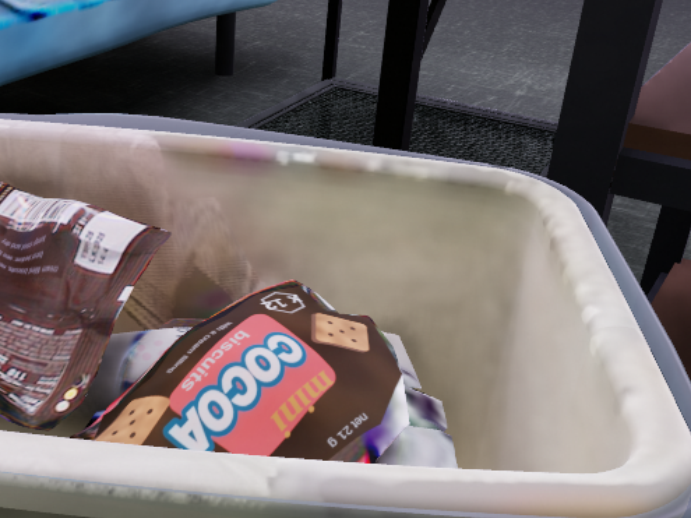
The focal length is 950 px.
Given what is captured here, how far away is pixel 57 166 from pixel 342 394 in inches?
6.66

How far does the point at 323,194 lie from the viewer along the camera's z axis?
0.403 meters

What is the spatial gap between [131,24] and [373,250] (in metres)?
1.055

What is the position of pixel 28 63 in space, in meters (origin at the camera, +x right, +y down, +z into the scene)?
(-0.400, -0.247, 1.175)

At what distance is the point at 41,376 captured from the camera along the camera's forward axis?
336 millimetres

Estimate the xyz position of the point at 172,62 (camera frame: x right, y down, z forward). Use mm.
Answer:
(-358, -406, 1947)

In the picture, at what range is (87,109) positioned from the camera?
5.339 feet

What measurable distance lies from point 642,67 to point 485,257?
0.427 ft

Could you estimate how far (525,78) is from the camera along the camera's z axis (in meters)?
2.059

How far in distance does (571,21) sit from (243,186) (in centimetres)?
241.2

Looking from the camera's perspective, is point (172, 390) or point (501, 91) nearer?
point (172, 390)

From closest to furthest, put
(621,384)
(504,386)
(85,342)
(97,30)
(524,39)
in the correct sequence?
(621,384) → (85,342) → (504,386) → (97,30) → (524,39)

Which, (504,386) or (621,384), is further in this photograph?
(504,386)

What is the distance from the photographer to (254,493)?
206 millimetres

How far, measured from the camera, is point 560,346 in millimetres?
322

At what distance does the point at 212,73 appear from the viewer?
189.7 centimetres

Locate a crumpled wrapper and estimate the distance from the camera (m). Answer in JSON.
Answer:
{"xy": [35, 356], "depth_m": 0.342}

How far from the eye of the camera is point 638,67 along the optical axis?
44.2 cm
